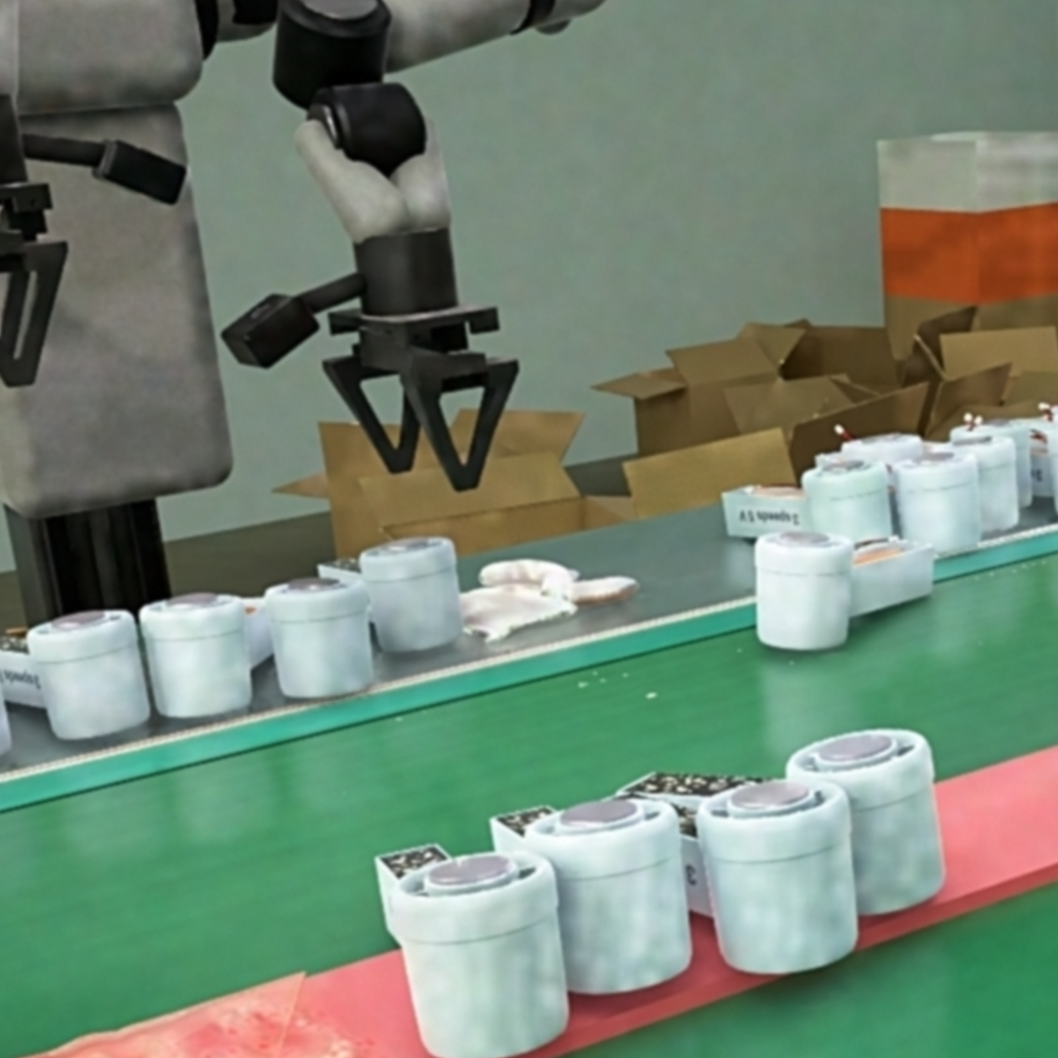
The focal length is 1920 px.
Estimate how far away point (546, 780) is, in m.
0.955
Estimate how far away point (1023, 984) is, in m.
0.718
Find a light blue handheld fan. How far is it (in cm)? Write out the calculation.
Location: (418, 597)
Edge pixels: (384, 544), (399, 651)
Size in pixels = √((399 - 384)² + (651 - 544)²) = 108 px
Real size ≈ 6.5 cm
Depth = focal length · real size / size in pixels = 1920 · 6.5 / 108 = 115.6 cm
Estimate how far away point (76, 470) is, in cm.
139.0
